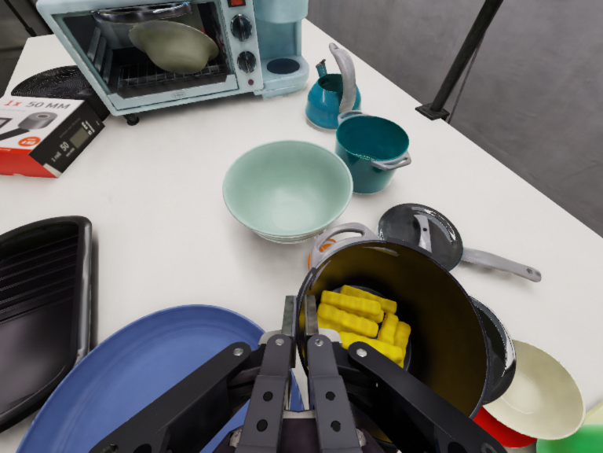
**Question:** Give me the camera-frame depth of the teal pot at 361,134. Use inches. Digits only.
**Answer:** 16.6

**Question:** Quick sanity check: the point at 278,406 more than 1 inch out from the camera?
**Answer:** Yes.

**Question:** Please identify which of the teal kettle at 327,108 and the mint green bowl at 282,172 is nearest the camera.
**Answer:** mint green bowl

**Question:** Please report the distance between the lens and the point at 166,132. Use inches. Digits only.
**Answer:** 19.7

